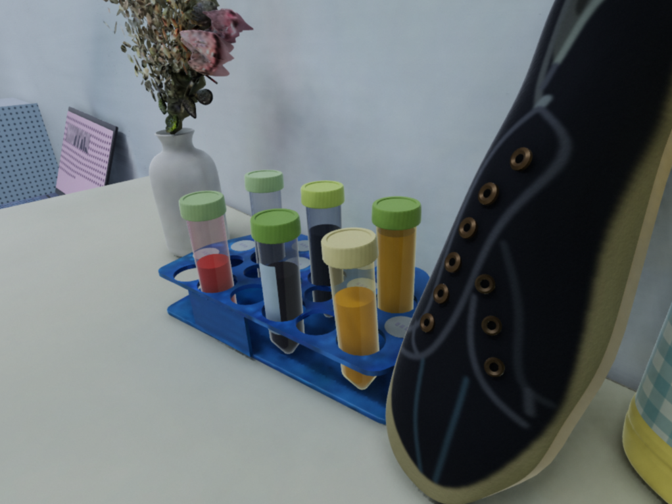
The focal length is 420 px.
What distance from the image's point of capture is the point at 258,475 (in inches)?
9.66

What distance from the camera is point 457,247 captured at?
7.72 inches

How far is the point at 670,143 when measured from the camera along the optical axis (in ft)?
0.62

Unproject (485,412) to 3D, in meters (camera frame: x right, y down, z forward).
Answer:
(0.068, 0.073, 0.191)

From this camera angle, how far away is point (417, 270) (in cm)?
36.0

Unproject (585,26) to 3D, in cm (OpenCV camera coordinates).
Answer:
(10.6, -9.6, 17.9)

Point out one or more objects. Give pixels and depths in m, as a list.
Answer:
- test tube (206, 246): 0.324 m

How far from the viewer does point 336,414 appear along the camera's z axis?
11.17 inches

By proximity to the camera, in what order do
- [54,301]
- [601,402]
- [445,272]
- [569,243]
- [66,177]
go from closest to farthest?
1. [569,243]
2. [445,272]
3. [601,402]
4. [54,301]
5. [66,177]

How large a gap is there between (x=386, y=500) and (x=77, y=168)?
1.12 m

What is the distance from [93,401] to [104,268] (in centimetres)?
22.3

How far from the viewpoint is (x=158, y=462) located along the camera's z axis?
0.837ft

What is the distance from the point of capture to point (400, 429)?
0.750ft

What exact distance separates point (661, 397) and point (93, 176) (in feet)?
3.56

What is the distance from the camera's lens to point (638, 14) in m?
0.17

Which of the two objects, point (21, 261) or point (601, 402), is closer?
point (601, 402)

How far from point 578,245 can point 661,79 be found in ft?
0.26

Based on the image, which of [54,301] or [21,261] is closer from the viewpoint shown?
[54,301]
